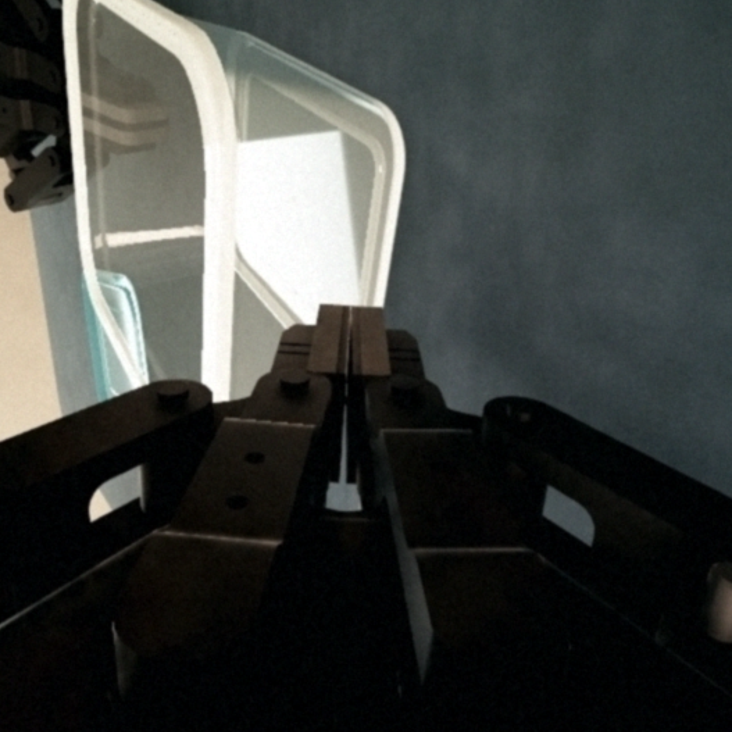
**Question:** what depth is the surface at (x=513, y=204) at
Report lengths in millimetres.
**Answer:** About 149 millimetres

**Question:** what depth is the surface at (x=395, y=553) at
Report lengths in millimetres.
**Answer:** About 83 millimetres

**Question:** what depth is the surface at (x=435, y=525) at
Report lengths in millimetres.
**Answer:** About 78 millimetres

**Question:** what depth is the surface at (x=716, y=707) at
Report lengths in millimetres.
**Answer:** About 67 millimetres

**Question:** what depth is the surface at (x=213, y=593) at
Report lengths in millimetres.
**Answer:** About 64 millimetres

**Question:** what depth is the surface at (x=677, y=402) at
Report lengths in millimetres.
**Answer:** About 124 millimetres

